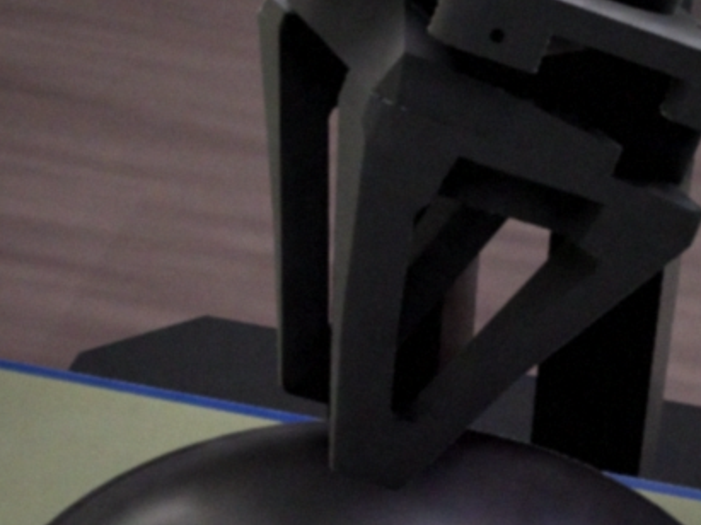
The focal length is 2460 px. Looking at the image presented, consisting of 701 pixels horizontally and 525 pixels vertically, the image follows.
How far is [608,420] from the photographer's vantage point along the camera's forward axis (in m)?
1.081

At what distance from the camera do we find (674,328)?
1.990 metres

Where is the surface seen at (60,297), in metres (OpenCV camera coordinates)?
(-0.234, 0.028, 1.997)

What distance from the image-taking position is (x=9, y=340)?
1.947 meters

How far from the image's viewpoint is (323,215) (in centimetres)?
48.3

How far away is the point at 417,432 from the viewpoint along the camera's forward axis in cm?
45.5

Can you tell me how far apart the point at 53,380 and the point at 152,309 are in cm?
139.8

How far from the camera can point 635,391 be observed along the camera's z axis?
3.508ft

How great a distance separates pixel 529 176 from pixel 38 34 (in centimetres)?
197.3

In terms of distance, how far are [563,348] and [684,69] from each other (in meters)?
0.658

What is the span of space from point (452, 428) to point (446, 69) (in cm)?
7.7

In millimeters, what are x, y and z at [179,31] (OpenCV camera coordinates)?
(-164, -223, 2374)

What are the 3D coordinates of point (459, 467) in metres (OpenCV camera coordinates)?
(0.021, 0.040, 0.479)

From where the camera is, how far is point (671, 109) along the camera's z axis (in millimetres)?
417

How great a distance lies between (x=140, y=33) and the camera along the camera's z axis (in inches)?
93.22

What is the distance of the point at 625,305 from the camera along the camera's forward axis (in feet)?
3.434

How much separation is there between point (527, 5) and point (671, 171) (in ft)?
0.187
